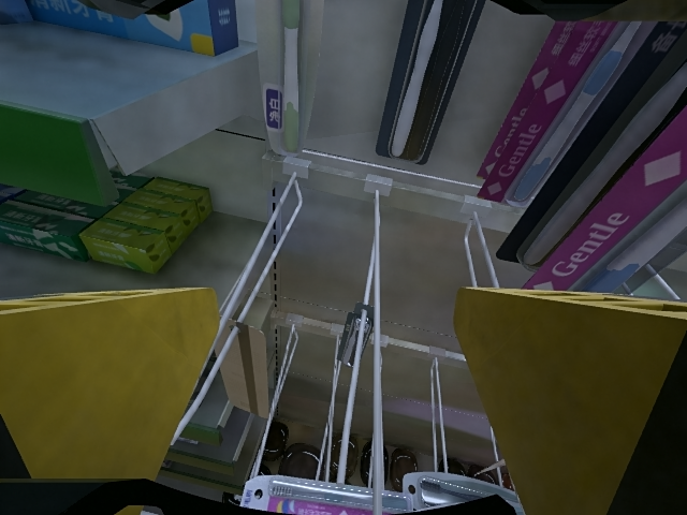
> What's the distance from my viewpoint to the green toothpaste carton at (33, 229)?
13.2 inches.
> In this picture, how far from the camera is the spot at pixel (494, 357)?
2.9 inches.
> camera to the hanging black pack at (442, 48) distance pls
9.3 inches.
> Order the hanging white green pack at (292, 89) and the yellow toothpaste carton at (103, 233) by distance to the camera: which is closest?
The hanging white green pack.
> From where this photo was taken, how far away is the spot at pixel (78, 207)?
14.5 inches.
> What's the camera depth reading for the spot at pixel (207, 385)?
8.4 inches.
